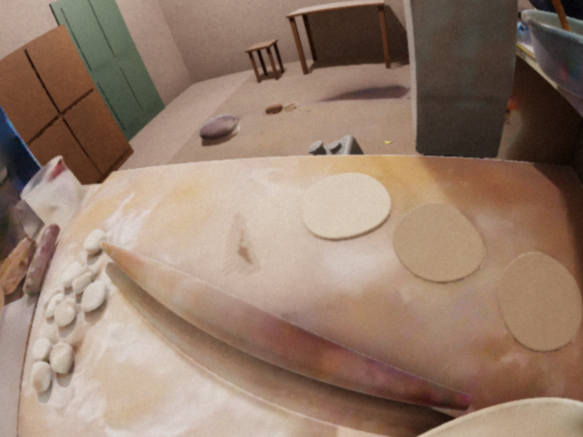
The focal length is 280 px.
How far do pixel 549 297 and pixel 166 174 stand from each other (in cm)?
42.5

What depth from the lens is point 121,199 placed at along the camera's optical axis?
1.149 feet

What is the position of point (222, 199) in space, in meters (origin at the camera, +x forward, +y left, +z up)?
(0.284, 0.070, 0.019)

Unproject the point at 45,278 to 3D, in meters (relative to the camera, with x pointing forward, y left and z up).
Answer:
(0.280, 0.336, -0.082)

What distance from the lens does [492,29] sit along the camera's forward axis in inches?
9.90

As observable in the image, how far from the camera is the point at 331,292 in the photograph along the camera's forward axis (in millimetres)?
185

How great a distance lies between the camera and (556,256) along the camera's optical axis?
0.478 feet

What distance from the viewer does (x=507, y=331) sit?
130 millimetres

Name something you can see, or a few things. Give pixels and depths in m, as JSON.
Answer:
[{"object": "white translucent container", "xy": [51, 182], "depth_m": 0.360}, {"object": "wooden rolling pin", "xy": [209, 305], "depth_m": 0.165}, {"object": "cleaver", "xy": [7, 357], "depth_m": 0.197}, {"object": "dough wrapper", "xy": [337, 215], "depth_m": 0.228}]

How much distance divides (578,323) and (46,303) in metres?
0.49

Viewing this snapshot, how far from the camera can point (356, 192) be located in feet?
0.79

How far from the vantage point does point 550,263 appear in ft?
0.47

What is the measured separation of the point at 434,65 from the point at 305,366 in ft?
1.31

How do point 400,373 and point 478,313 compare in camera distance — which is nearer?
point 400,373

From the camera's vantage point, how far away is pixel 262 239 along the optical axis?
0.23m

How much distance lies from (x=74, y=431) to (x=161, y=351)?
120mm

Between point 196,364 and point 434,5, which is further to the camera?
point 434,5
